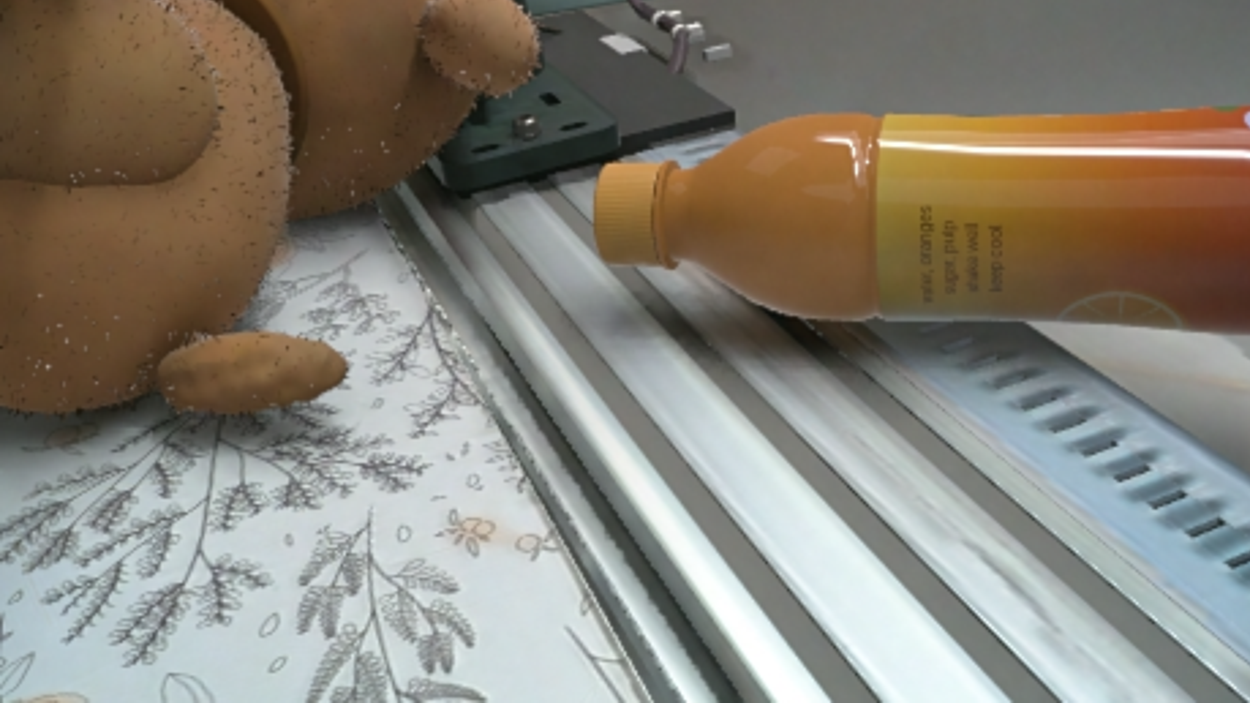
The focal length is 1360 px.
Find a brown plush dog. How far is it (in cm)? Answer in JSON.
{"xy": [328, 91], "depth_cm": 44.4}
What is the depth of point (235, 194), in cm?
37.7
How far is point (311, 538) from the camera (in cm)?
32.1
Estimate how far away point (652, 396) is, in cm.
37.0
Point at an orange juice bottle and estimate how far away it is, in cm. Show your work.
Pixel: (1183, 178)
Opposite edges: (1017, 117), (1017, 320)
Apparent span = 320 - 117 = 203 px
Actual span ≈ 5.5 cm
Depth = focal length · actual span / apparent span = 1360 · 5.5 / 203 = 36.8 cm
